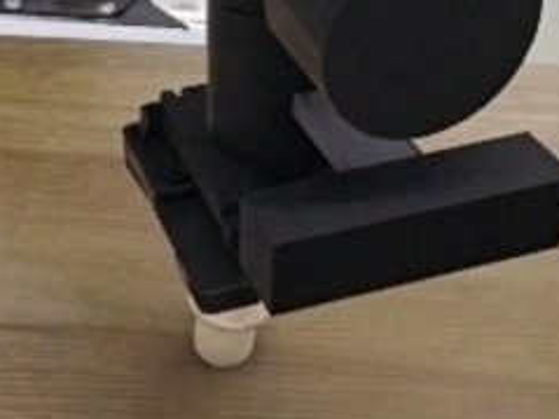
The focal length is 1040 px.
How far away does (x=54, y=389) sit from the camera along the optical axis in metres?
0.493

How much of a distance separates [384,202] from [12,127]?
377 mm

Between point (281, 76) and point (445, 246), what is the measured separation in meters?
0.078

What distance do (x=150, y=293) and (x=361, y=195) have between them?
26.5 cm

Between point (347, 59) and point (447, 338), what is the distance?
307 mm

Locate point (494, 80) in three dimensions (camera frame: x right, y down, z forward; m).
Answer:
(0.054, -0.032, 0.277)

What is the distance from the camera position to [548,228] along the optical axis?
311 mm

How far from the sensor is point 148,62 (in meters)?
0.666

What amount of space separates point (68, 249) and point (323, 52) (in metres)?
0.330

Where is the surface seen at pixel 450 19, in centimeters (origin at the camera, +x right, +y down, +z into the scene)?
(4.0, -4.5, 26.1)

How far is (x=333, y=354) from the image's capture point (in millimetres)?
524

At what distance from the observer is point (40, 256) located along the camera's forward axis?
0.549m

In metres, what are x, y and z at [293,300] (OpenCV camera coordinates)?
(0.004, 0.025, 0.289)

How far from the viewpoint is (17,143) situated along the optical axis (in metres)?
0.605

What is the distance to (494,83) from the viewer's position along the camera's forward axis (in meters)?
0.278

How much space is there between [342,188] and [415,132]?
1.13 inches

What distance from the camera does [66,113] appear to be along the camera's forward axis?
2.057 feet

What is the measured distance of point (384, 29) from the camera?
25.6cm
